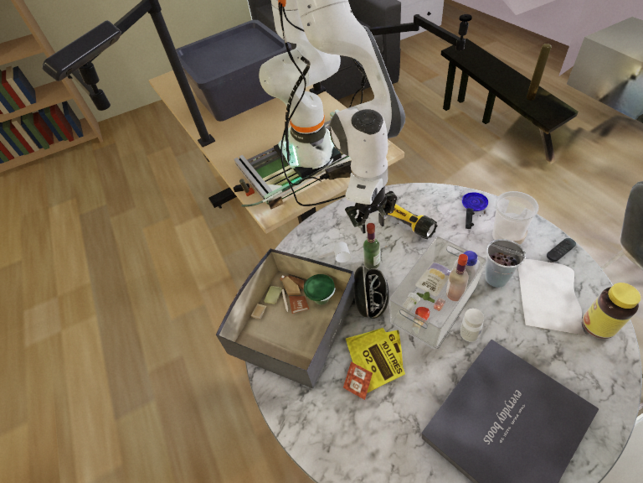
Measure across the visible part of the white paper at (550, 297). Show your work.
Actual span ≈ 14.5 cm
Opposite edges: (522, 301), (575, 294)
Span in pixels = √((575 − 522)² + (301 − 294)²) = 53 px
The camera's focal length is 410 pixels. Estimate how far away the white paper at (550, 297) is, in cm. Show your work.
Distance from the camera = focal length × actual span / span in pixels = 410 × 14.5 / 53 = 112.2 cm
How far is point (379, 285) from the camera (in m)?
1.229
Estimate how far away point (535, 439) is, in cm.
90.1
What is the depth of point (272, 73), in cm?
116.3
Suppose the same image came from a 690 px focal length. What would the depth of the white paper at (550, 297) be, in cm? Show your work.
Distance from the camera = focal length × actual span / span in pixels = 690 × 14.5 / 53 = 188.8 cm
